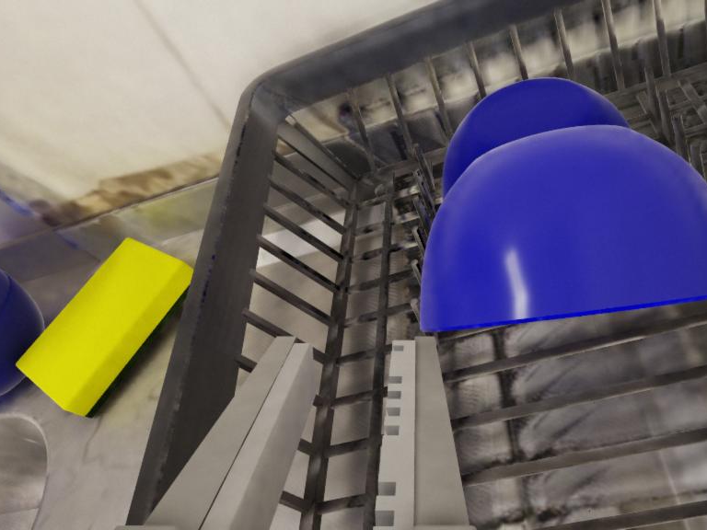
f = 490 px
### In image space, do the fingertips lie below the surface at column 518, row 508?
no

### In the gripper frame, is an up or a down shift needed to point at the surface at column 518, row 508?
down

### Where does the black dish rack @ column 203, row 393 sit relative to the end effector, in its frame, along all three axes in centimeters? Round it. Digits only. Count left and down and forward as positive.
+7, +5, +8

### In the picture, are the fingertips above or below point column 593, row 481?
above

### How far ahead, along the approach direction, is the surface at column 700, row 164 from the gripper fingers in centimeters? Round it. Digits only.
15

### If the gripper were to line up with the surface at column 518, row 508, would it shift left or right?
right

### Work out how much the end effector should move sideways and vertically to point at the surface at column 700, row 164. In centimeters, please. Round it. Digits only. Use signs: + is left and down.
-14, -2

